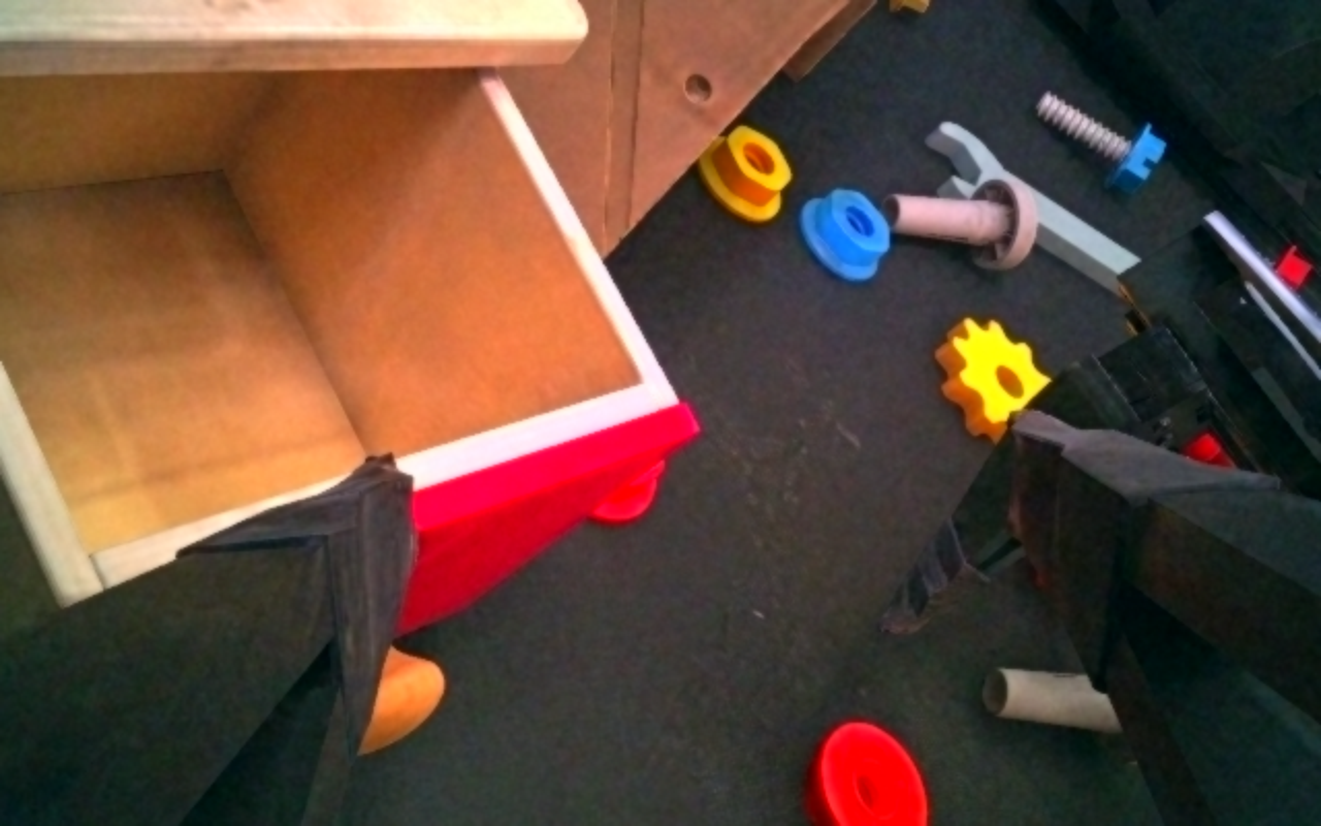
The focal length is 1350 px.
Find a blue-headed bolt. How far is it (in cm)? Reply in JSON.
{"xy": [1148, 147], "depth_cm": 61.6}
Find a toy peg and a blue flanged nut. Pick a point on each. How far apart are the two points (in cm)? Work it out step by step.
Toy peg: pixel (997, 209), depth ≈ 51.0 cm
Blue flanged nut: pixel (863, 236), depth ≈ 46.6 cm
Offset in the image plane ≈ 5.9 cm
Depth offset = 51.0 − 46.6 = 4.4 cm
Straight-line distance = √(offset in the image plane² + depth offset²) = √(5.9² + 4.4²) = 7.4 cm
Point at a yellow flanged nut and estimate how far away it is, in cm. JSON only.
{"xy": [760, 164], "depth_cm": 46.1}
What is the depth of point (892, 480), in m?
0.428
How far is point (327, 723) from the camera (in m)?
0.125
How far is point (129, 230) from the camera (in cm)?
29.4
